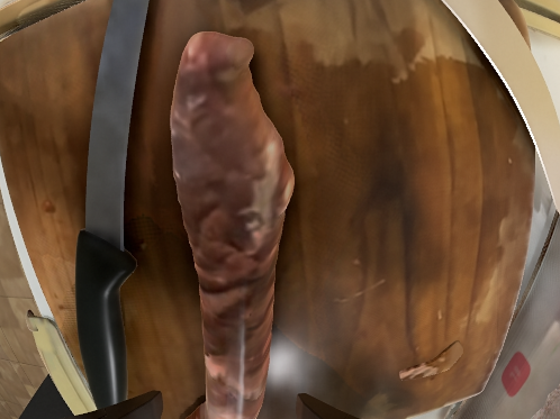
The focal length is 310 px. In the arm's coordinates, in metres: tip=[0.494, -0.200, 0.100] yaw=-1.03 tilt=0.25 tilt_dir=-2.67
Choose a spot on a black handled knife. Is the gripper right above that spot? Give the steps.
Black handled knife: pixel (102, 304)
Spot straight below the gripper: (231, 370)
Gap right in the picture ≈ -0.063 m
Gap up in the picture ≈ 0.033 m
Picture right, in the arm's axes = (cos(yaw), sin(yaw)) = (cos(-1.03), sin(-1.03)) = (0.515, -0.857)
Picture up, in the arm's axes = (-sin(yaw), cos(yaw)) = (0.857, 0.515)
Move = gap right × picture right + gap up × picture up = -0.063 × (0.515, -0.857) + 0.033 × (0.857, 0.515) = (-0.004, 0.071) m
Target = tip + move = (0.494, -0.200) + (-0.004, 0.071) = (0.490, -0.129) m
Distance to move = √((-0.004)² + 0.071²) = 0.071 m
Lined up (within 0.02 m)? 0.071 ≥ 0.02, so no
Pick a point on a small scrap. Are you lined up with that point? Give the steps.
Small scrap: pixel (442, 361)
Spot straight below the gripper: (231, 370)
Gap right in the picture ≈ 0.136 m
Gap up in the picture ≈ -0.024 m (measured in the arm's xy plane; from this camera angle, the point appears above the landing spot)
Picture right, in the arm's axes = (cos(yaw), sin(yaw)) = (cos(-1.03), sin(-1.03)) = (0.515, -0.857)
Picture up, in the arm's axes = (-sin(yaw), cos(yaw)) = (0.857, 0.515)
Move = gap right × picture right + gap up × picture up = 0.136 × (0.515, -0.857) + (-0.024) × (0.857, 0.515) = (0.049, -0.129) m
Target = tip + move = (0.494, -0.200) + (0.049, -0.129) = (0.543, -0.329) m
Distance to move = √(0.049² + (-0.129)²) = 0.138 m
Lined up (within 0.02 m)? 0.138 ≥ 0.02, so no
